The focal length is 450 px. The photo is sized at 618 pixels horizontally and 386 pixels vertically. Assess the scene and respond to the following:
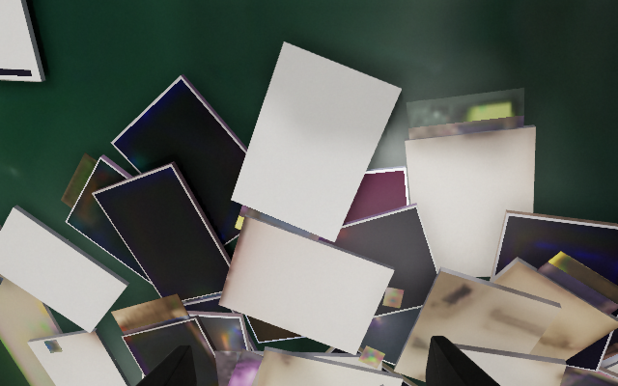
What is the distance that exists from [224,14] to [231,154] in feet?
0.170

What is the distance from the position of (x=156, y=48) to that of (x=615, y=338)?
210 millimetres

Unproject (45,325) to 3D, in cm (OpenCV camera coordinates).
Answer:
(-14.4, 7.3, 24.6)

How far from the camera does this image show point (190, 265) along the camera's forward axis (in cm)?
20.1

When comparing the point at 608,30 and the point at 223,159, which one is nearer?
the point at 608,30

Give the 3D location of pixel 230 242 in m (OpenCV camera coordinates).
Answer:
(-0.035, 0.022, 0.201)

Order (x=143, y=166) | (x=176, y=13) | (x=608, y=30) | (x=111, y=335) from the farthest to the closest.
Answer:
(x=111, y=335)
(x=143, y=166)
(x=176, y=13)
(x=608, y=30)

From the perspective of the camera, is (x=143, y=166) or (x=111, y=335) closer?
(x=143, y=166)

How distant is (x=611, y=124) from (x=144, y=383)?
0.525 ft

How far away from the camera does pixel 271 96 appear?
162mm

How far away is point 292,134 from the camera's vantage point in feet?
0.542

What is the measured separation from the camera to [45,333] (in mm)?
249

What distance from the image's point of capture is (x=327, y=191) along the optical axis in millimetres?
170

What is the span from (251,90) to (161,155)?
48 millimetres

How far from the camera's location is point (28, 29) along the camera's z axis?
168 millimetres

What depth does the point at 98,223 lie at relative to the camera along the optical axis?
0.205 m

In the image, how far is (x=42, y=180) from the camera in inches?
8.08
